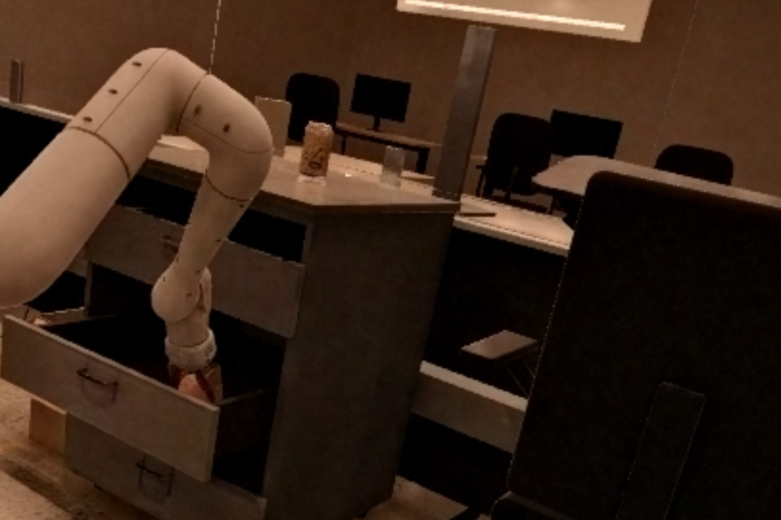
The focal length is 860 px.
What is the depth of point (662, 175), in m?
1.84
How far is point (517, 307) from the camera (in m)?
2.15
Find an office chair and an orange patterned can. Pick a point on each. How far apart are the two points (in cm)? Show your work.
Office chair: at (695, 486), depth ≈ 115.8 cm
Orange patterned can: at (317, 141), depth ≈ 195.3 cm
Gap in the image plane ≈ 86.9 cm
Depth gap = 195.3 - 115.8 = 79.5 cm
Distance = √(gap in the image plane² + depth gap²) = √(86.9² + 79.5²) = 117.8 cm
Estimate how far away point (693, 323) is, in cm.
112.4
